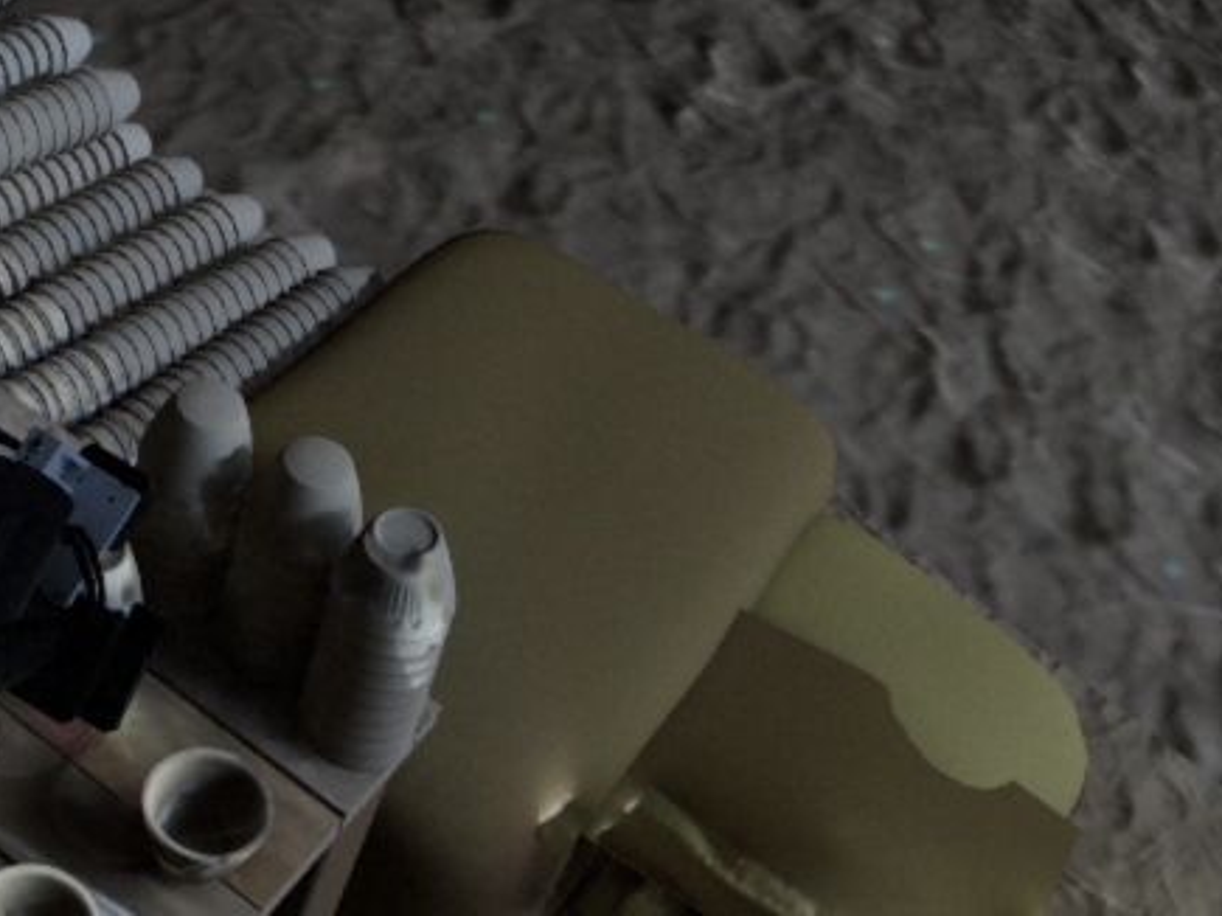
Measured side to side, is the clay cup at (386, 580) larger than 110 mm? Answer: no
What's the camera's distance to the clay cup at (386, 580)? Answer: 1042 mm
